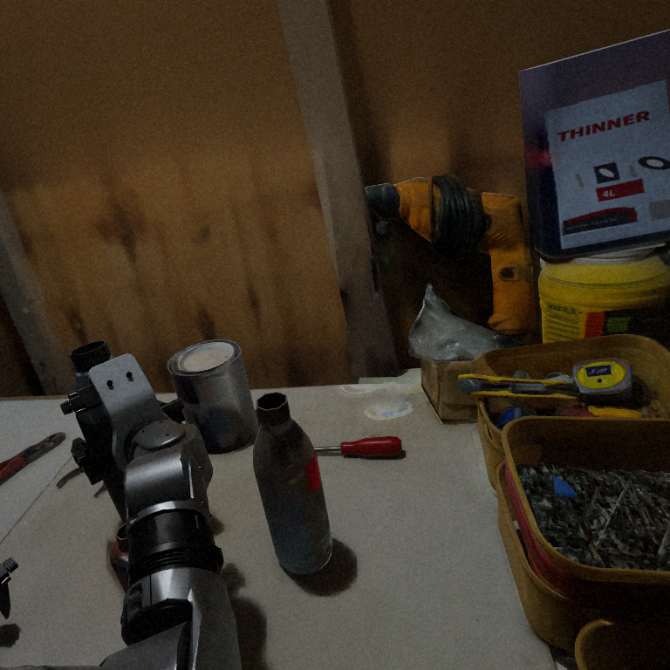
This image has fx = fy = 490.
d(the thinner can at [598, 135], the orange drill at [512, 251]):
16.1 cm
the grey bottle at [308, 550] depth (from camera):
48.4 cm
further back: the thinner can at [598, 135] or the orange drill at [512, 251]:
The orange drill
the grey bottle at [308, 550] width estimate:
6.0 cm
